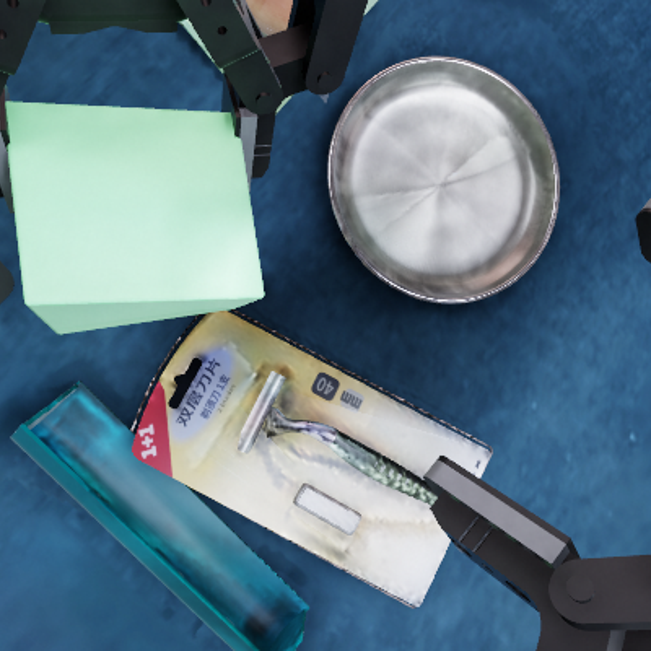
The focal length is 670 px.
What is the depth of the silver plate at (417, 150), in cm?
37.7
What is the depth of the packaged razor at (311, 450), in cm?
35.2
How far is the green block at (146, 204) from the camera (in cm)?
19.4
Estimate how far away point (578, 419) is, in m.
0.41
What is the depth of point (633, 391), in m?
0.41
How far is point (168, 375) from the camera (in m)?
0.34
